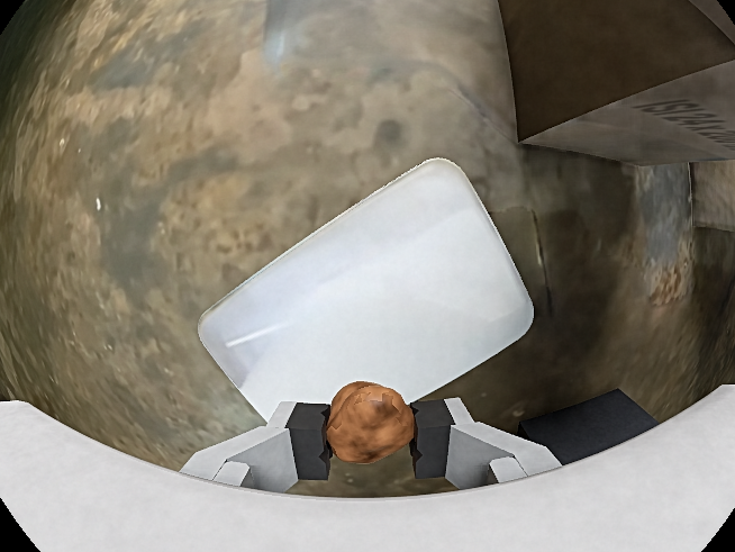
### As seen in the photo, which lies farther from the camera: the point at (x=274, y=414) or the point at (x=608, y=139)?
The point at (x=608, y=139)

### Not the pixel distance, the real one: how far is the point at (x=392, y=436) from the point at (x=274, y=414)?
Approx. 1.3 inches

### Is the point at (x=392, y=436) or the point at (x=402, y=284) the nearer one?
The point at (x=392, y=436)

